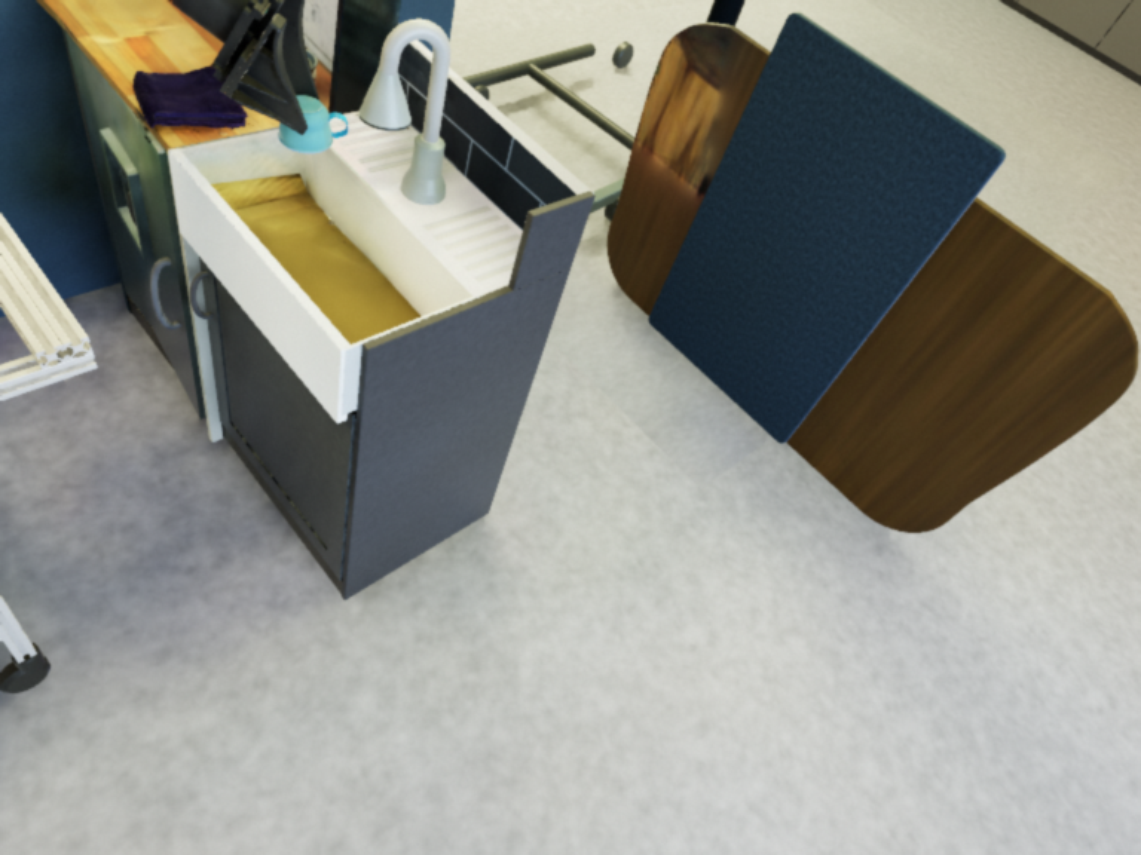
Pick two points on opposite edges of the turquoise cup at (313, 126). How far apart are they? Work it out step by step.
True span ≈ 5.4 cm
Endpoints: (298, 151), (325, 108)
Span in the image = √((325 - 298)² + (151 - 108)²) = 51 px
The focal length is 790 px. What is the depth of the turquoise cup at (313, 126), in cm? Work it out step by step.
Distance from the camera = focal length × true span / span in the image = 790 × 5.4 / 51 = 83.6 cm
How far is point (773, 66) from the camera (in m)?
1.25
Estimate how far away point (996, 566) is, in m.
1.52
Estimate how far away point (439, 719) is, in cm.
106.8
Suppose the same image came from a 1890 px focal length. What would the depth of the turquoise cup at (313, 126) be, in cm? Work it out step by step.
Distance from the camera = focal length × true span / span in the image = 1890 × 5.4 / 51 = 200.1 cm
